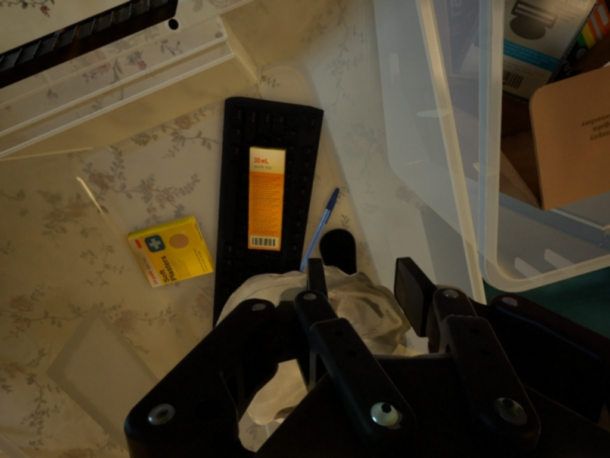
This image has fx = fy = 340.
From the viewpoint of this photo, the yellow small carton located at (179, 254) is 465 millimeters away.
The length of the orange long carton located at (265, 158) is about 134 millimeters.
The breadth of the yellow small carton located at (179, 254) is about 93 millimeters.
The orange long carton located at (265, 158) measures 43 millimeters across.
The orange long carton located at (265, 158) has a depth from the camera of 408 millimeters.
